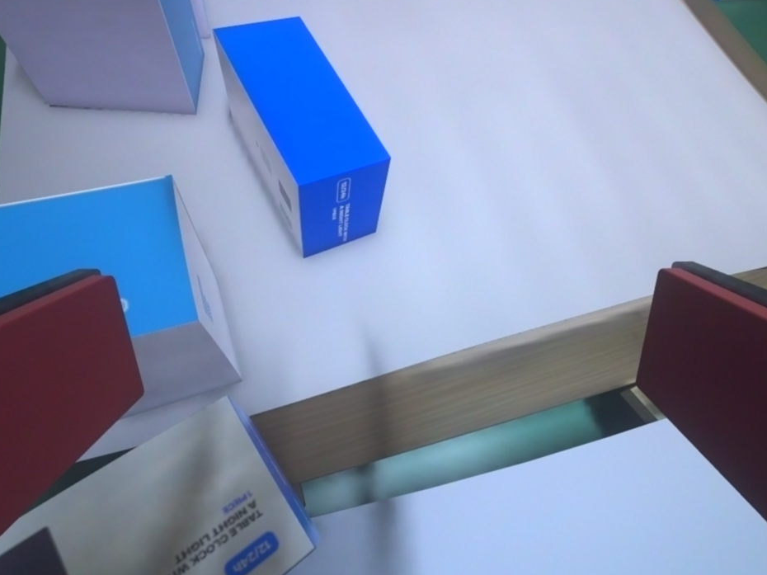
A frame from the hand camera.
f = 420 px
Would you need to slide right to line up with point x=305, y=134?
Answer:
no
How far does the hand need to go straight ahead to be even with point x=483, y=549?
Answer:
0.148 m
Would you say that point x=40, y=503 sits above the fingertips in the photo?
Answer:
no
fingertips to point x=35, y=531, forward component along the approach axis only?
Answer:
0.085 m
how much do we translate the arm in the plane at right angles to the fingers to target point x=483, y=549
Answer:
right by 0.058 m, down by 0.238 m
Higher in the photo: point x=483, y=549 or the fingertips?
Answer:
the fingertips
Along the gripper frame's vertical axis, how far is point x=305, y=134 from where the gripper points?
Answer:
up by 0.037 m
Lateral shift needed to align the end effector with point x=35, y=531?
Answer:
left by 0.173 m
